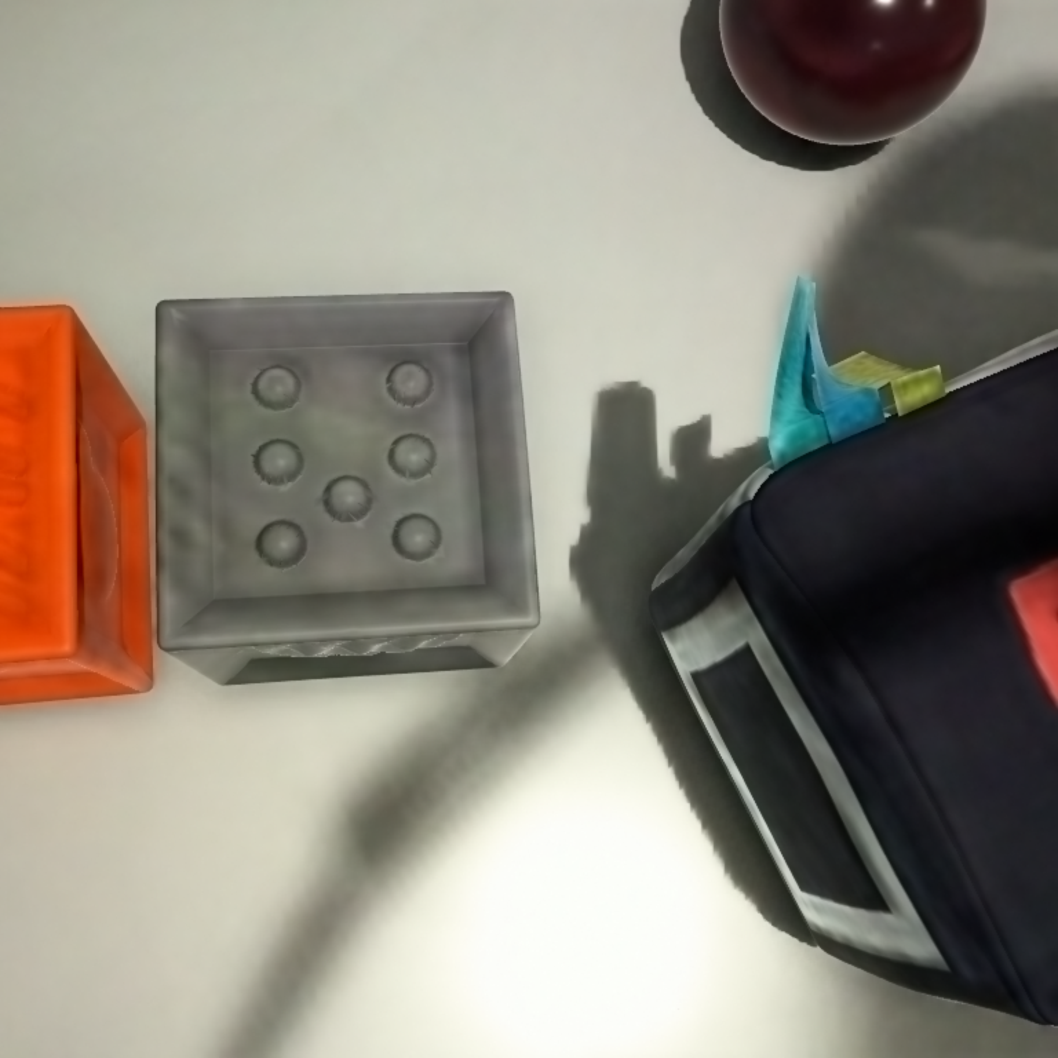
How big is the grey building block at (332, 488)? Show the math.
Real size ≈ 5.5 cm
Edges: (155, 493), (530, 483)
Apparent size = √((530 − 155)² + (493 − 483)²) = 375 px
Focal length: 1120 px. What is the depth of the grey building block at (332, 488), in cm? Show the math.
Distance = focal length × real size / apparent size = 1120 × 5.5 / 375 = 16.4 cm
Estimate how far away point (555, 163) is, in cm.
24.3
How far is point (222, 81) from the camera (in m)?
0.239
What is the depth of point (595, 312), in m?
0.236
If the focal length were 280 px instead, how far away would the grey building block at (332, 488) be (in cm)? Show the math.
Distance = focal length × real size / apparent size = 280 × 5.5 / 375 = 4.1 cm
